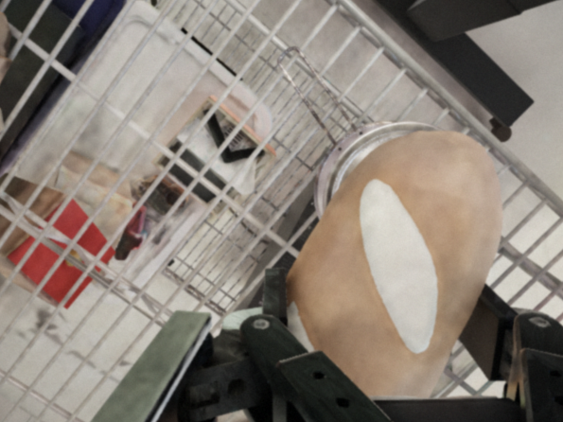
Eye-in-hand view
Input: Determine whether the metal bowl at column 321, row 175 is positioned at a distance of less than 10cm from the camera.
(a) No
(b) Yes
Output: (a)
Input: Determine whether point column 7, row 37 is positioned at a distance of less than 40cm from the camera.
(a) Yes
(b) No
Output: (a)
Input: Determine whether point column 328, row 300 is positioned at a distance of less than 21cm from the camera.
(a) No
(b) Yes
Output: (b)
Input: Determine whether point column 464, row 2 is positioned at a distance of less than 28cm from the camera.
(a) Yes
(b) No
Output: (b)
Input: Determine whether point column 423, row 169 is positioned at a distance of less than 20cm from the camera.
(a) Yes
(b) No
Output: (a)
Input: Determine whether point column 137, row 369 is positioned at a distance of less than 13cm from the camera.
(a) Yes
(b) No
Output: (a)
